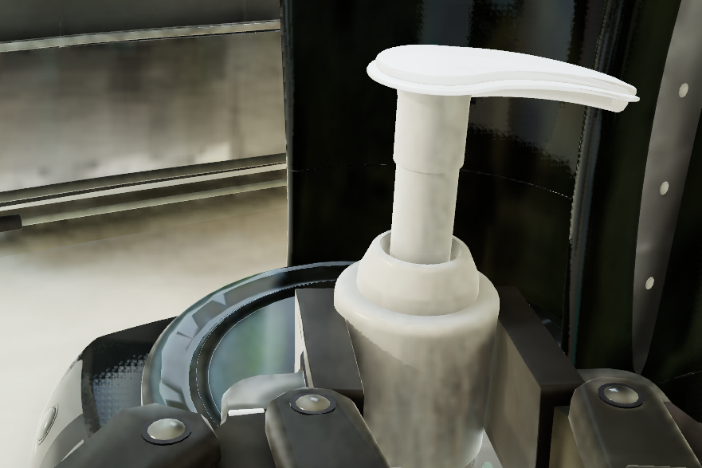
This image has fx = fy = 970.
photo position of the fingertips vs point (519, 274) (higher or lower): Lower.
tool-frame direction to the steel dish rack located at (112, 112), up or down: Down.
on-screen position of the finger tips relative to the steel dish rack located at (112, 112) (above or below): Below.
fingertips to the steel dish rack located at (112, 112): 34.5 cm.
